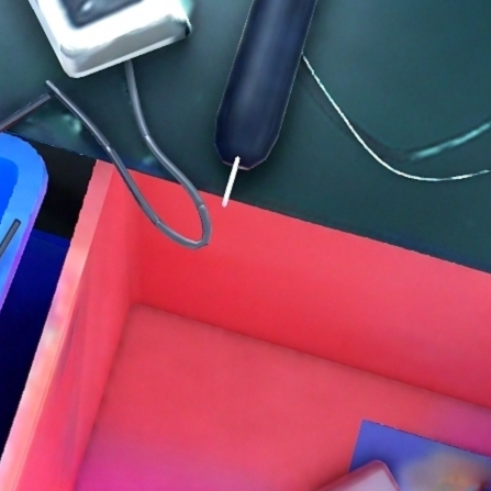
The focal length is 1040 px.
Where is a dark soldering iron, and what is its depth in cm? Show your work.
Position in the image: (242, 109)
Opposite edges: (246, 20), (306, 37)
Apparent span = sqrt((306 - 246)**2 + (37 - 20)**2) = 62 px
Real span ~ 3.5 cm
Distance = focal length * real span / apparent span = 1040 * 3.5 / 62 = 58.7 cm
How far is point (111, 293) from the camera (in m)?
0.815
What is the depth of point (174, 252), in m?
0.826
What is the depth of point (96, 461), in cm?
93.9
